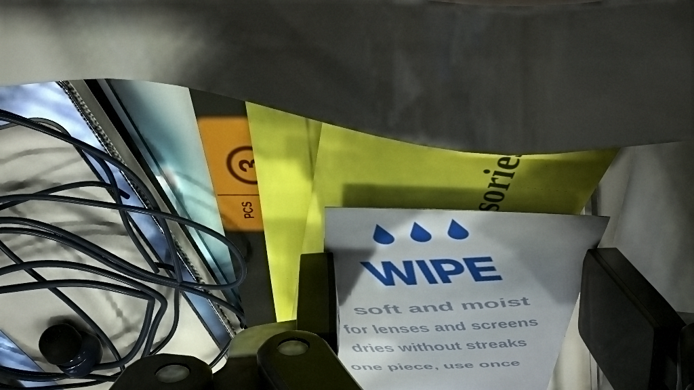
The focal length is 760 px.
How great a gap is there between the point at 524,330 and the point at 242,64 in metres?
0.127

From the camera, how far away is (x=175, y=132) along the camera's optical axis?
0.175m

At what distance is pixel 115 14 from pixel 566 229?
0.108m

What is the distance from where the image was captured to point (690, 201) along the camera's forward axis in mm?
169

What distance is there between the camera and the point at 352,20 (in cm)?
6.7

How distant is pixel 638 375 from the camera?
140 millimetres

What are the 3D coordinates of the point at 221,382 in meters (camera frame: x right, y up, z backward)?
(-0.020, -0.030, -0.123)

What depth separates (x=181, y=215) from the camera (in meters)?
0.193

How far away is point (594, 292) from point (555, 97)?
4.09 inches

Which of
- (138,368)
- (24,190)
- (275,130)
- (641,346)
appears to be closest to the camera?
(138,368)

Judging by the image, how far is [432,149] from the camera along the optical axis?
16.3 cm

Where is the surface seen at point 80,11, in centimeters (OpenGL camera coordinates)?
(-2.8, 1.9, -8.0)

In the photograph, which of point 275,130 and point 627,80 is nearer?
point 627,80

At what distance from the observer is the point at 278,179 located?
0.576ft

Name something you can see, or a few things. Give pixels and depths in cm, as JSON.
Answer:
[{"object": "earphones", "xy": [74, 357], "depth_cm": 22.6}]

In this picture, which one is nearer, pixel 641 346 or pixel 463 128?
pixel 463 128

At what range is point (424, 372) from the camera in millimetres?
194
